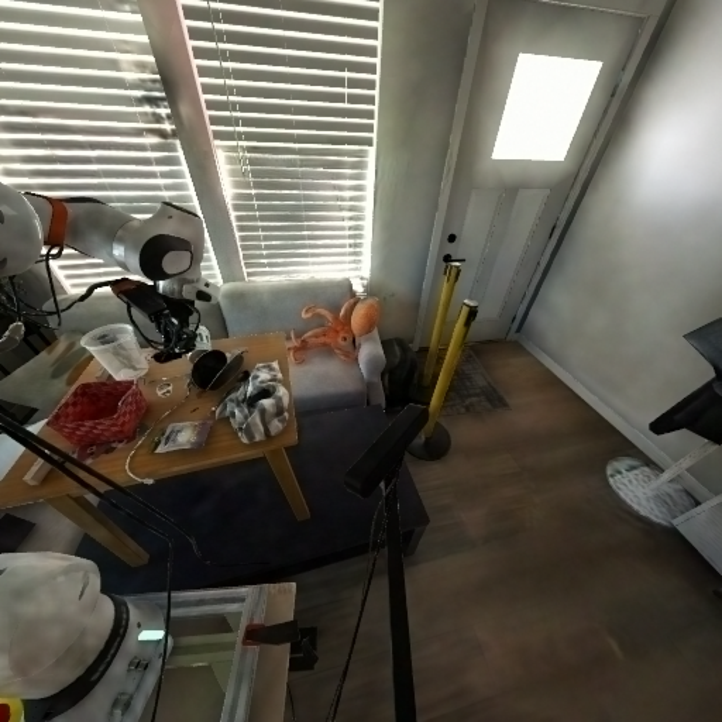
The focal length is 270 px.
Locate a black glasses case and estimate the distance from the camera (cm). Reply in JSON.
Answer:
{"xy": [207, 371], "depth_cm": 83.3}

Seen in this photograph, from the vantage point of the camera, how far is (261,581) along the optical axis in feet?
3.49

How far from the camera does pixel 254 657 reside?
20.27 inches

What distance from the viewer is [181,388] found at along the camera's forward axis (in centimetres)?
78.5

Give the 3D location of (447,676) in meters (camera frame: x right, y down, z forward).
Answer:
(0.315, 1.146, 0.984)

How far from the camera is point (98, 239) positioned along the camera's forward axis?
448 millimetres

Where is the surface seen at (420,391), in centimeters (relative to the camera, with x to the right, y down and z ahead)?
(45.7, 23.1, 206.4)

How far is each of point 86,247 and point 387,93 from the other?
161.3cm

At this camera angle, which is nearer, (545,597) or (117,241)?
(117,241)

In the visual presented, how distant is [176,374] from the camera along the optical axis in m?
0.83

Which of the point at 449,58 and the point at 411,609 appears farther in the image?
the point at 449,58

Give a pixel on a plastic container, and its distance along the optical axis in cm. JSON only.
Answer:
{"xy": [124, 353], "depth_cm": 75.2}

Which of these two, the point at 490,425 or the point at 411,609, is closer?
the point at 411,609

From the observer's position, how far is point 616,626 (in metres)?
1.10

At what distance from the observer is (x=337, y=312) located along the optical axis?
191.3 centimetres

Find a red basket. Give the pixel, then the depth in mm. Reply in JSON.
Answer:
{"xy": [76, 415], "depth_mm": 646}

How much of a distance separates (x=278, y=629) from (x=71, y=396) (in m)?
0.69

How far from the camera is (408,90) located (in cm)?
139.6

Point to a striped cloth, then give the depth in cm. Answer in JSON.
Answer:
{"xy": [274, 409], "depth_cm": 67.2}

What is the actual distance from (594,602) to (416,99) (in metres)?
2.52

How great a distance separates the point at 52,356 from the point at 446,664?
2.31 meters
